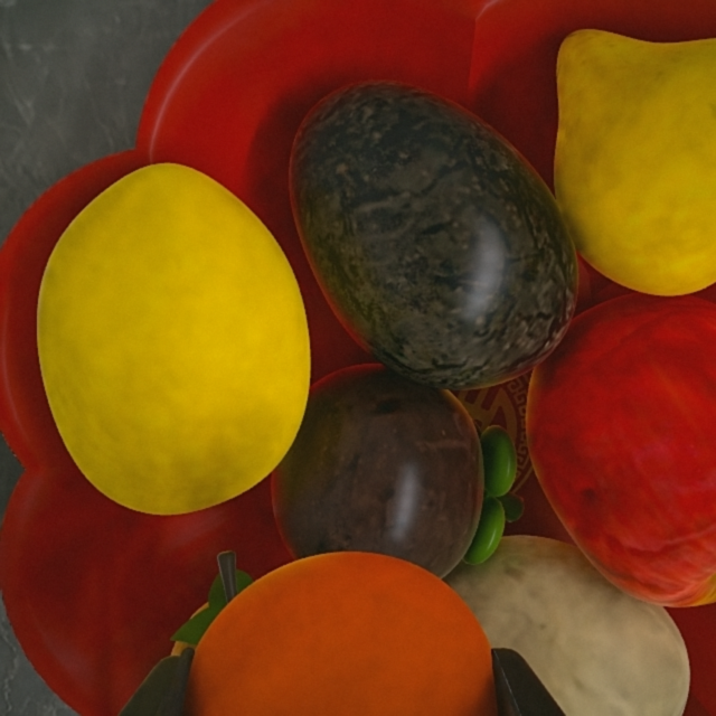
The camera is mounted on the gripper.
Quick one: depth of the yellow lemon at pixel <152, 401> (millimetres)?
approximately 133 millimetres

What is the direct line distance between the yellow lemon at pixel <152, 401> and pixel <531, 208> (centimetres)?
approximately 9.0 centimetres

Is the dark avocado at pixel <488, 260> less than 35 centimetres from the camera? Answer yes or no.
yes

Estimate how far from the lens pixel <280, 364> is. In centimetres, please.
approximately 14.5 centimetres

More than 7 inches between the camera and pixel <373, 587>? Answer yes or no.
no

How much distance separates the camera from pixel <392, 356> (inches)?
approximately 6.3 inches

